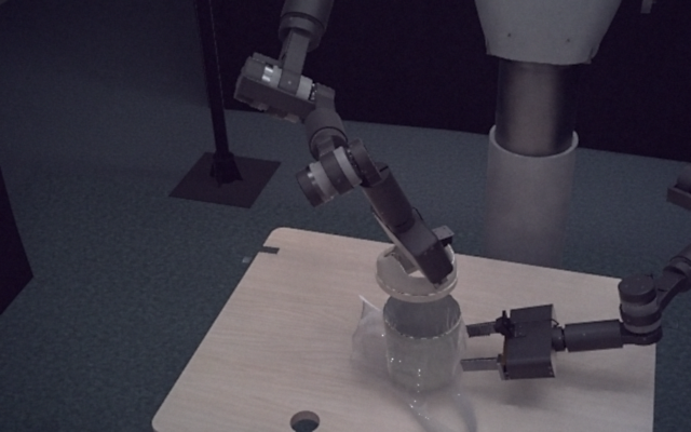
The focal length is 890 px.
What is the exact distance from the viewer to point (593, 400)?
1.495 m

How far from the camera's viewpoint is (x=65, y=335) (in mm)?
2630

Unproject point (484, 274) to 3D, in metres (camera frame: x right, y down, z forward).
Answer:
(0.279, 0.118, 1.780)

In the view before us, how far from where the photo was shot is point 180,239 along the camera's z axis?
3.008 metres

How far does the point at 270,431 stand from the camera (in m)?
1.464

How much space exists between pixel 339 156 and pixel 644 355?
2.432 feet

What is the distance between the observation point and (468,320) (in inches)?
65.78

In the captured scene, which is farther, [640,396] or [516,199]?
[516,199]

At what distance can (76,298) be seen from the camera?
2768 millimetres

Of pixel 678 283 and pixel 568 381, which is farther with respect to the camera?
pixel 568 381

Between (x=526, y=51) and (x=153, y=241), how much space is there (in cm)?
173.9

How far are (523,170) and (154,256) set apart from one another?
1.535 meters

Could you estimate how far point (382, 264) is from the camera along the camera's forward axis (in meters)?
1.420

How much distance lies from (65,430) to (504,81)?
145.9 cm

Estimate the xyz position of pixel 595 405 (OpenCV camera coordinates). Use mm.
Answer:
(419, 317, 1485)

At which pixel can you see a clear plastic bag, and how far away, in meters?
(392, 362), 1.475 meters

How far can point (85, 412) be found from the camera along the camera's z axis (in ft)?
7.791

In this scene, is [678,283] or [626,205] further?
[626,205]
